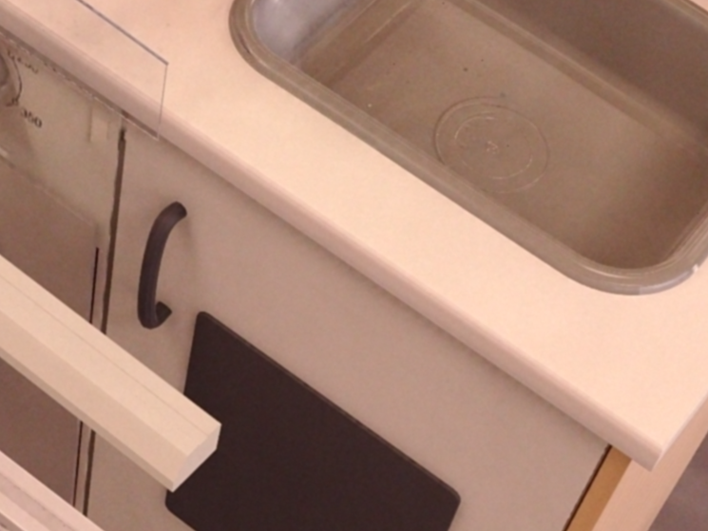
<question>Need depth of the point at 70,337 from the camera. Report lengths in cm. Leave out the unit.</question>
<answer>73.5</answer>
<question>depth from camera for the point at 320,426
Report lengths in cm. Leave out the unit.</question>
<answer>91.2</answer>
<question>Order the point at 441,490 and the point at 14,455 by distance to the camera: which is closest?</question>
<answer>point at 441,490</answer>
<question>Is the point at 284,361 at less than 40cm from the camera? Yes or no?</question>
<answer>No.</answer>
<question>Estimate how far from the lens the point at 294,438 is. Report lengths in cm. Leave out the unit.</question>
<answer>93.5</answer>
